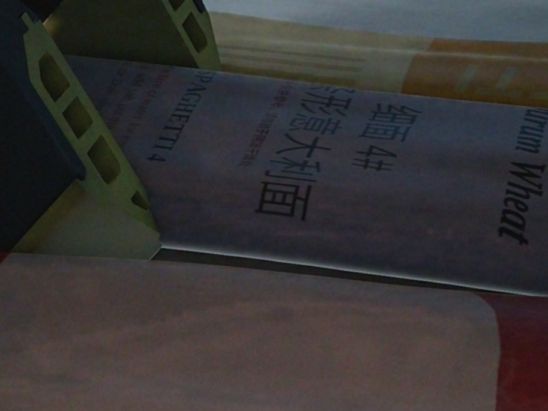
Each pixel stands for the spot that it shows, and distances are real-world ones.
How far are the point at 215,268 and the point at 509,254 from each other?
0.224 ft

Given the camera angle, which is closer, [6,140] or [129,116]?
[6,140]

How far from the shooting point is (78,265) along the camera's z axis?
1.373 ft

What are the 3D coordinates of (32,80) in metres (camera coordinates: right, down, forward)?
(-0.054, -0.028, 0.420)

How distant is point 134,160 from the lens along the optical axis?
456 mm

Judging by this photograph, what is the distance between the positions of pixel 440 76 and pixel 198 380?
0.168 metres

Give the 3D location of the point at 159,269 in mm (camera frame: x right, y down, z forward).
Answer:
(-25, 14, 416)

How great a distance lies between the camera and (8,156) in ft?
1.388

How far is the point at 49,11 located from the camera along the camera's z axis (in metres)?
0.506

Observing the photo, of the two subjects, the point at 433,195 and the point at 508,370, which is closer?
the point at 508,370

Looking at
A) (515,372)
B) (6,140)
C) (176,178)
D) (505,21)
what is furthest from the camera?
(505,21)

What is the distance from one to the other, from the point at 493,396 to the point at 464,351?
0.050ft

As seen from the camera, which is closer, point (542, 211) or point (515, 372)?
point (515, 372)

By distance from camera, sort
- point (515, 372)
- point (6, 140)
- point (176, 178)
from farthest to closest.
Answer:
point (176, 178)
point (6, 140)
point (515, 372)

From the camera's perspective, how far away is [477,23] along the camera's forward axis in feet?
2.074

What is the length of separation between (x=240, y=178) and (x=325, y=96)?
46 mm

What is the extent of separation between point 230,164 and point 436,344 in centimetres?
8.6

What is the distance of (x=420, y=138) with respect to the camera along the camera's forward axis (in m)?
0.463

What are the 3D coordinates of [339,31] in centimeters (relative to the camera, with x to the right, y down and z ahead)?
(2.0, -5.3, 57.6)

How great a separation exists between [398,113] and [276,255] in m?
0.057

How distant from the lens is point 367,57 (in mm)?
537

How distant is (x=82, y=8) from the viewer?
503 millimetres

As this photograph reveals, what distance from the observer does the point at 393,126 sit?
47.0 cm
